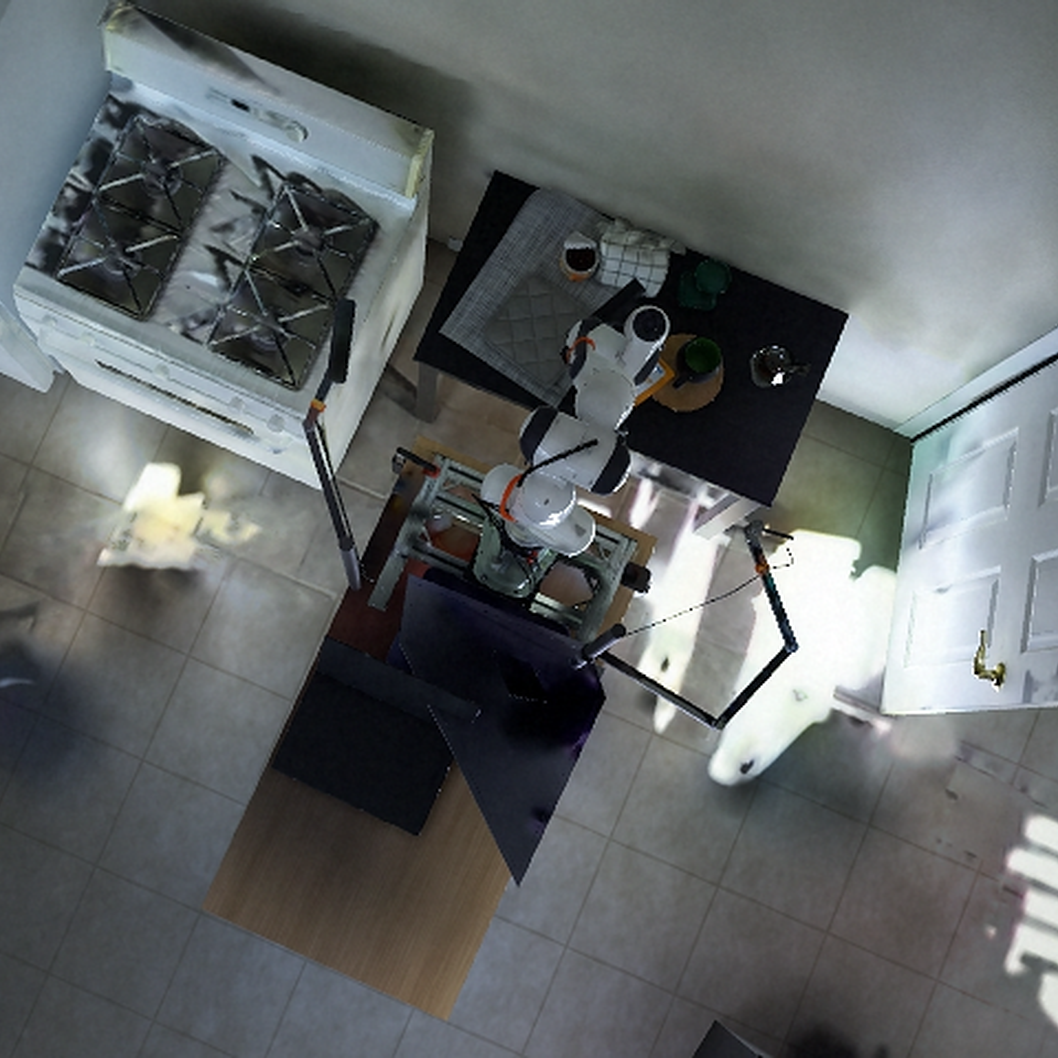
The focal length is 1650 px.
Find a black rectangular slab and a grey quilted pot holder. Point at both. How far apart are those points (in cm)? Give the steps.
Black rectangular slab: pixel (378, 752), depth ≈ 376.0 cm
Grey quilted pot holder: pixel (534, 342), depth ≈ 386.9 cm
Difference in the image plane ≈ 101.5 cm
Depth difference = 386.9 - 376.0 = 10.9 cm
Total distance = sqrt(difference in the image plane^2 + depth difference^2) = sqrt(101.5^2 + 10.9^2) = 102.1 cm
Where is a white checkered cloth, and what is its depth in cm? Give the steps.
Pixel: (646, 265)
Edges: (599, 244), (665, 273)
Apparent span = sqrt((665 - 599)^2 + (273 - 244)^2) = 72 px
Physical span ≈ 16.9 cm
Distance from the camera = focal length * physical span / apparent span = 1650 * 16.9 / 72 = 387.3 cm
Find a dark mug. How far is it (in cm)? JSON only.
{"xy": [695, 358], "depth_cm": 385.2}
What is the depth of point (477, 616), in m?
3.670
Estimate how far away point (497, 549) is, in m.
3.688
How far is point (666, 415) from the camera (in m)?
3.853
